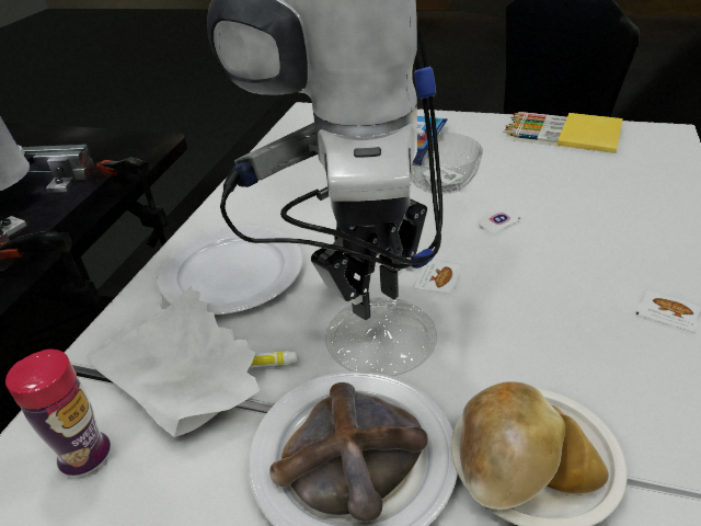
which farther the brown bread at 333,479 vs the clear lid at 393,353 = clear lid
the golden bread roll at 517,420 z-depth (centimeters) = 47.1
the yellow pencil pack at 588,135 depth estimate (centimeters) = 100.3
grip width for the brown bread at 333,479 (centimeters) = 10.0
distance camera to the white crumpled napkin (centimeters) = 65.3
